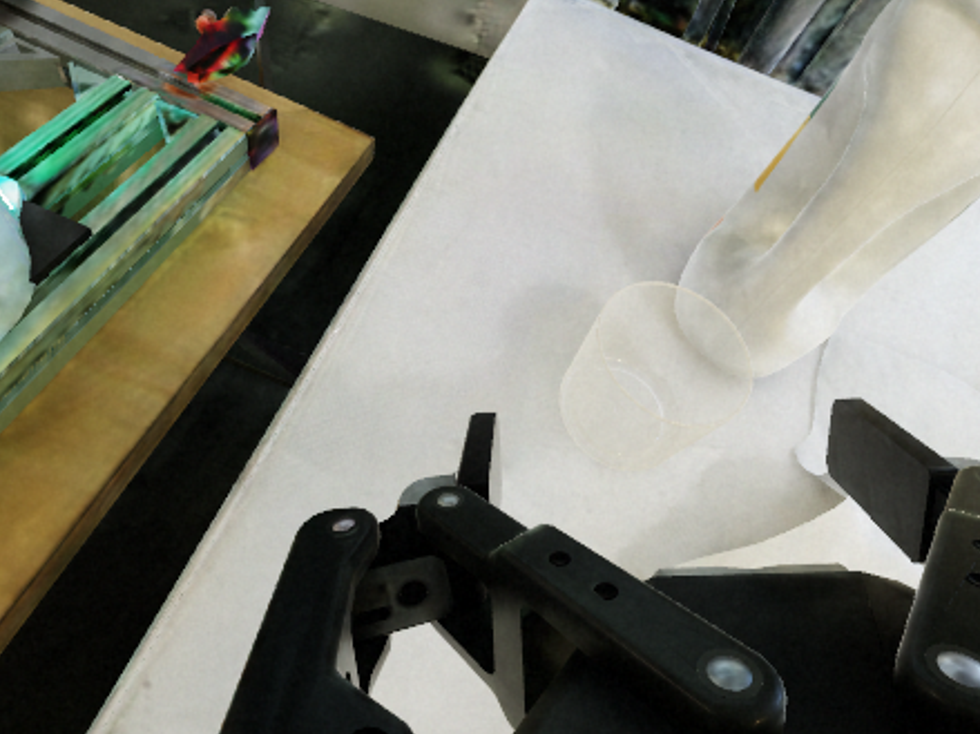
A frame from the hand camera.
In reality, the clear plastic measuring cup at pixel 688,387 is 83 mm wide.
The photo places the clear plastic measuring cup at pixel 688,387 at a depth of 272 mm.
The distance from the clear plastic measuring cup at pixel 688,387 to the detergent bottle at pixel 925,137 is 133 mm.
